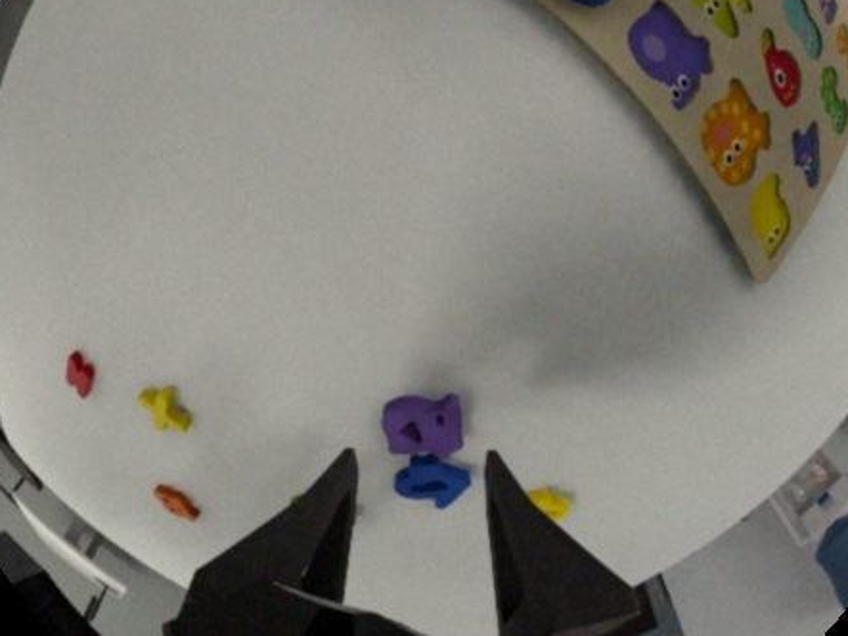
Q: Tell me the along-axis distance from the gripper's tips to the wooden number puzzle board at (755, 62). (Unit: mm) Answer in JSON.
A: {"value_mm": 30}
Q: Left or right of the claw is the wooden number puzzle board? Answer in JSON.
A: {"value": "right"}
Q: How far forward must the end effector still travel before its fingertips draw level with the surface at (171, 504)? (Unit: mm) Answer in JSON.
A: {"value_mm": 17}
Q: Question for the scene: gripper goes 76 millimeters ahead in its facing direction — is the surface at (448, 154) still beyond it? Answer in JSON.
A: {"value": false}
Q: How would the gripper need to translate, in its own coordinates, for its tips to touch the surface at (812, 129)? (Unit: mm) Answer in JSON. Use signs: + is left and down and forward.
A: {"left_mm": -192, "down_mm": -140, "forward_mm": 34}
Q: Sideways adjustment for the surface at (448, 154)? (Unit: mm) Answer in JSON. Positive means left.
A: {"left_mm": -10}
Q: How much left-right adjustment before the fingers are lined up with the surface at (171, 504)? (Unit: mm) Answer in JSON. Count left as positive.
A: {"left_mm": 198}
